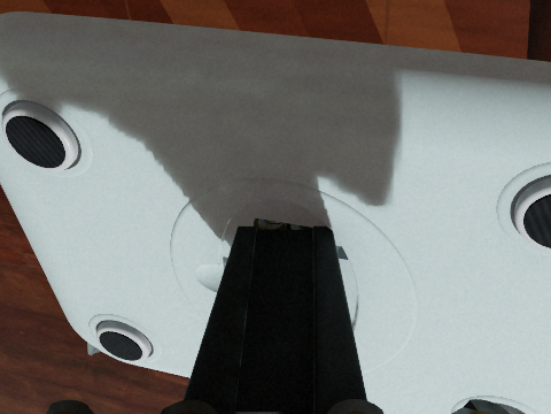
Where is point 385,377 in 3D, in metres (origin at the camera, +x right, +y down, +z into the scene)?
(0.033, 0.051, 0.187)

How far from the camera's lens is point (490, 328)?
15.8 centimetres

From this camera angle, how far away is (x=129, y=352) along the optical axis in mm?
217

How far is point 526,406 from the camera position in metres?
0.175

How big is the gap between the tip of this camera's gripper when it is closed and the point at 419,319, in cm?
3.9

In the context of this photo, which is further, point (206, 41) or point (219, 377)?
point (206, 41)

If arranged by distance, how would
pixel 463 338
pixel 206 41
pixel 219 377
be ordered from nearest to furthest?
pixel 219 377
pixel 206 41
pixel 463 338

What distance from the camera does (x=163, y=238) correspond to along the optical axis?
174mm

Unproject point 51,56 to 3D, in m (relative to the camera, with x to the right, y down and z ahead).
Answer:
(-0.051, -0.034, 0.146)

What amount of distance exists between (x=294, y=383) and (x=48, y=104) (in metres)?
0.089

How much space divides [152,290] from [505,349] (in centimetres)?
10.3

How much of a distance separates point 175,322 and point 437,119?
0.115m

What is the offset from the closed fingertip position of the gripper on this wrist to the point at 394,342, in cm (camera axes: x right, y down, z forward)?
(3.0, 2.2, 1.6)

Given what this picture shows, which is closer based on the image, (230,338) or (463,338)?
(230,338)

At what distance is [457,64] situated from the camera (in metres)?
0.122

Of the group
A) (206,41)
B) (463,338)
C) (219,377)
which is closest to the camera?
(219,377)

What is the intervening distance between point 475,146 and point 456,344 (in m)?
0.066

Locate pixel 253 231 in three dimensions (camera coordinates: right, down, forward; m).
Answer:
(-0.005, 0.006, 0.151)

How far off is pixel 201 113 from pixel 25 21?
48mm

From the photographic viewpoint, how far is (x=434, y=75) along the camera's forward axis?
0.122 m

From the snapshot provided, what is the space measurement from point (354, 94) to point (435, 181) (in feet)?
0.083

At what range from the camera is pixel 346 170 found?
13.8 centimetres

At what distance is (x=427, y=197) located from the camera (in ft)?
0.444

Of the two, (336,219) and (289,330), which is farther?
(336,219)

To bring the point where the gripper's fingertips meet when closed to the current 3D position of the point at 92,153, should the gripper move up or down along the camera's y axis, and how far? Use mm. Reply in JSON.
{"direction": "up", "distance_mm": 29}

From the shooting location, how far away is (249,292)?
134mm

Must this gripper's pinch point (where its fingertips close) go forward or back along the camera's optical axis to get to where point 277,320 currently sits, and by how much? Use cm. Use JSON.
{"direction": "back", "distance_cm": 3.0}
